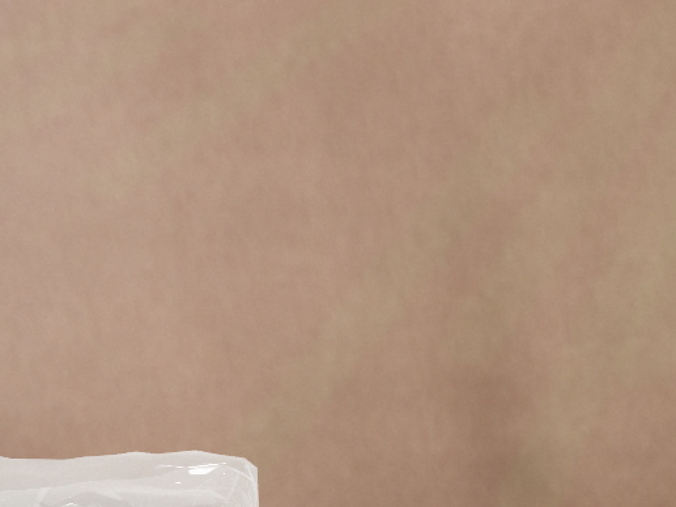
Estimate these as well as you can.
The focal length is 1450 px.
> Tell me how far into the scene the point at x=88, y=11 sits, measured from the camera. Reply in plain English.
The range from the camera to the point at x=88, y=11 is 0.176m.
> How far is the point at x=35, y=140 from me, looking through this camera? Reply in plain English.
The point at x=35, y=140 sits 0.180m from the camera.
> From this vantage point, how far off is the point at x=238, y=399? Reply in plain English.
From the lens, the point at x=238, y=399 is about 0.194m away.
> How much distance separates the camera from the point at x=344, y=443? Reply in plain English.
As far as I can tell, the point at x=344, y=443 is 0.199m from the camera.
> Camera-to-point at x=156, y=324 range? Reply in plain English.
The point at x=156, y=324 sits 0.189m from the camera.
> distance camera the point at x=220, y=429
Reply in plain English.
The depth at the point at x=220, y=429 is 0.195m.
